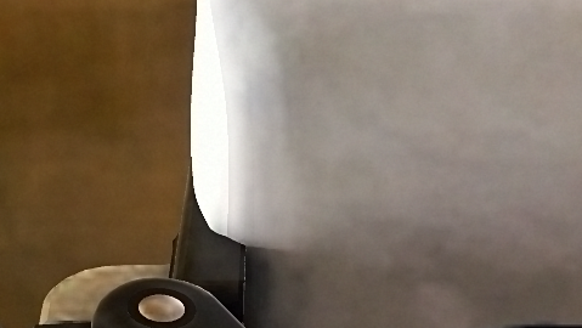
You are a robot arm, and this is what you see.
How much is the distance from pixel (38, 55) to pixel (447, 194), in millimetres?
150 mm
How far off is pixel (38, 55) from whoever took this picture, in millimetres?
265 mm
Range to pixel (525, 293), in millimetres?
137 mm
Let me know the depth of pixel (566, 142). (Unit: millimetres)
131 mm
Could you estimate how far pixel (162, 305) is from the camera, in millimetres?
117 mm
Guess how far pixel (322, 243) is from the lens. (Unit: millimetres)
133 mm
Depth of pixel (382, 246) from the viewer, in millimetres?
134 mm
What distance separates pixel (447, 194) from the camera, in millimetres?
132 mm
